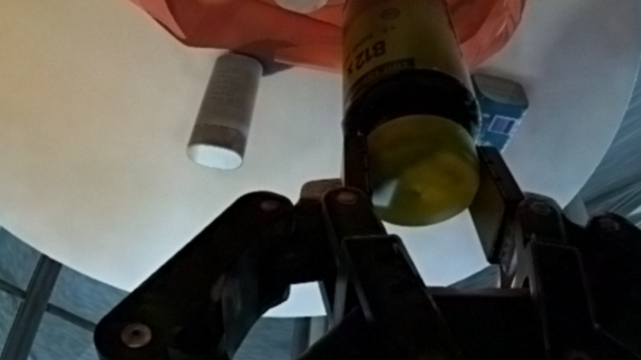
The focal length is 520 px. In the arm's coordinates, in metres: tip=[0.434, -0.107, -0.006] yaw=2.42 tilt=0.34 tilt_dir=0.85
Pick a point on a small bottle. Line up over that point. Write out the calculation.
Small bottle: pixel (221, 106)
Going straight down, the gripper lands at: (407, 83)
Gap right in the image ≈ -0.115 m
Gap up in the image ≈ -0.151 m
Image right, in the arm's axes = (cos(yaw), sin(yaw)) = (cos(2.42), sin(2.42)) = (-0.751, 0.661)
Image up, in the arm's axes = (-sin(yaw), cos(yaw)) = (-0.661, -0.751)
Move = gap right × image right + gap up × image up = -0.115 × (-0.751, 0.661) + (-0.151) × (-0.661, -0.751) = (0.186, 0.037) m
New position = tip + move = (0.434, -0.107) + (0.186, 0.037) = (0.620, -0.070) m
Length of the move = √(0.186² + 0.037²) = 0.190 m
Lined up to begin with (within 0.02 m)? 0.190 ≥ 0.02, so no
